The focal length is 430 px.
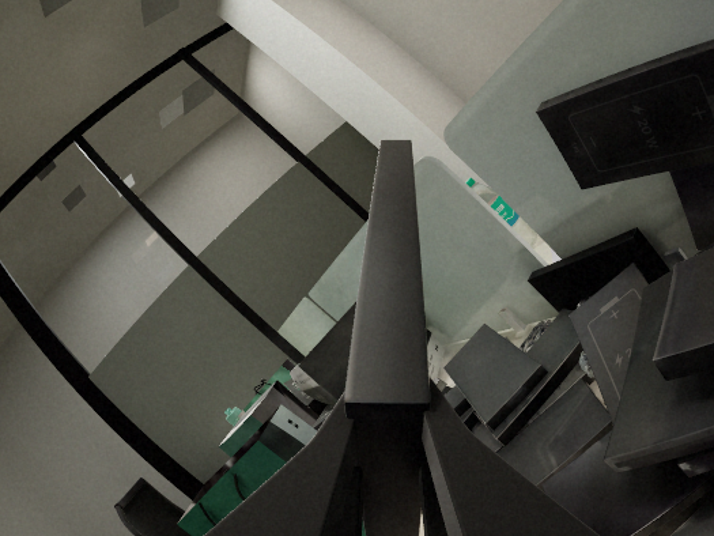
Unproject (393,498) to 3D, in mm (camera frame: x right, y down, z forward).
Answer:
(9, 63, 107)

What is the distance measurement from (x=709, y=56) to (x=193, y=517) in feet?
2.575

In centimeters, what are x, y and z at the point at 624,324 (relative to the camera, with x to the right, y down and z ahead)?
(25.8, 5.4, 35.9)

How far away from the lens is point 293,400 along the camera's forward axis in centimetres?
90.6

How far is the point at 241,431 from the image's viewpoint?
859 mm

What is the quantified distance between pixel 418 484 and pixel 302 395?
100.3cm

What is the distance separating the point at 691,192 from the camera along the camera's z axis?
11.66 inches

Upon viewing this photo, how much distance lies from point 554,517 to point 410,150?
0.654ft

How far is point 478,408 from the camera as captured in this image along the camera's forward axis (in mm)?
493

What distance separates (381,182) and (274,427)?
0.459 metres

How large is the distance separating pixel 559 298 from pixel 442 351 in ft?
1.367

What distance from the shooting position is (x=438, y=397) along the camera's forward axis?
0.297 ft

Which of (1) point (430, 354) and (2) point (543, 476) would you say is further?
(1) point (430, 354)

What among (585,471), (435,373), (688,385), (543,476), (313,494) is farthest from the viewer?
(435,373)

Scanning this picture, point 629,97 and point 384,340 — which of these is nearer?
point 384,340

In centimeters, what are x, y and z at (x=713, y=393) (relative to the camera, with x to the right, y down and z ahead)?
(19.5, 6.9, 17.4)

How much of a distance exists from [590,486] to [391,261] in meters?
0.269

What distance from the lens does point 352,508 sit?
9.1 centimetres

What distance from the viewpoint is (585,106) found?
320mm

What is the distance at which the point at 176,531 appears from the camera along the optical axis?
1388 millimetres

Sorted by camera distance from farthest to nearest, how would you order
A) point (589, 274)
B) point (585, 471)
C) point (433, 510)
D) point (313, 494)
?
point (589, 274)
point (585, 471)
point (433, 510)
point (313, 494)

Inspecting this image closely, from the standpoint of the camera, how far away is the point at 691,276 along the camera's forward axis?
0.214 meters

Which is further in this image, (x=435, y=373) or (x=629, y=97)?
(x=435, y=373)
